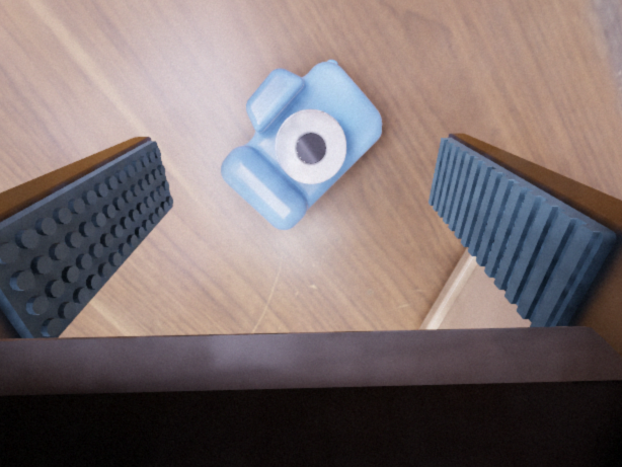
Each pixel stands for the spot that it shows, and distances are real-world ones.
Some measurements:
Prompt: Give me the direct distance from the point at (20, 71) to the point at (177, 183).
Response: 0.097 metres

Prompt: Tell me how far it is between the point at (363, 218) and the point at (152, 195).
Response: 0.134 metres

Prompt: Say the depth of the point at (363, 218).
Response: 0.197 metres

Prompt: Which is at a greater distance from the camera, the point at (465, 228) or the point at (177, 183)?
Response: the point at (177, 183)

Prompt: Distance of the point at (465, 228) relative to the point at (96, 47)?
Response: 0.202 metres

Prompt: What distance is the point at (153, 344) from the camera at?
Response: 0.026 metres

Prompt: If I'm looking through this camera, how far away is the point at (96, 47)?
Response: 0.165 metres

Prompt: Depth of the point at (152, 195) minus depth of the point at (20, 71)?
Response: -0.079 metres

